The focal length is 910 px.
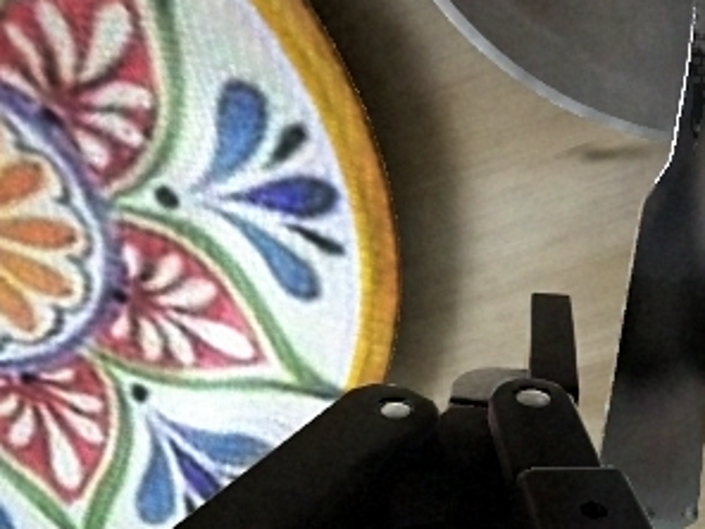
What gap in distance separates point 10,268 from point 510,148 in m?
0.149

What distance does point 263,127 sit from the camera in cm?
22.1

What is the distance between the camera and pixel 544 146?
227 mm

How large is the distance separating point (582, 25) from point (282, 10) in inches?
2.69

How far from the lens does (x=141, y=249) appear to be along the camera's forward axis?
0.851ft

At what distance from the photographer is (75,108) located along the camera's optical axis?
0.240 m

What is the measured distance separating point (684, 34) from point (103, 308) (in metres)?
0.180

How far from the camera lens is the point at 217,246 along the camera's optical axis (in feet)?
0.825

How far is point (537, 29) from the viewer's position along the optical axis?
0.551ft

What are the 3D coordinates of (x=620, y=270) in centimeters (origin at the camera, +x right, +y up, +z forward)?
(7.3, -0.2, 24.2)

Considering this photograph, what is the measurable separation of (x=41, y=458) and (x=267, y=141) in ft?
0.498

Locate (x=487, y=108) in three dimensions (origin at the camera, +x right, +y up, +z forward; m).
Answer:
(0.034, 0.039, 0.225)

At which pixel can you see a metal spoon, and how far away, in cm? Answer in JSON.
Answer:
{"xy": [670, 382], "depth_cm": 17.2}

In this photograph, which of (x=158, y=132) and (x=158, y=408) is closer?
(x=158, y=132)

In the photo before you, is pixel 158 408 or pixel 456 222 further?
pixel 158 408

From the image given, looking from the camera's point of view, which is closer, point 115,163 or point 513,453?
point 513,453

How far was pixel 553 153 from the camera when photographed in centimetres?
22.8

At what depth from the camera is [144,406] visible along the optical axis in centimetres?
29.0
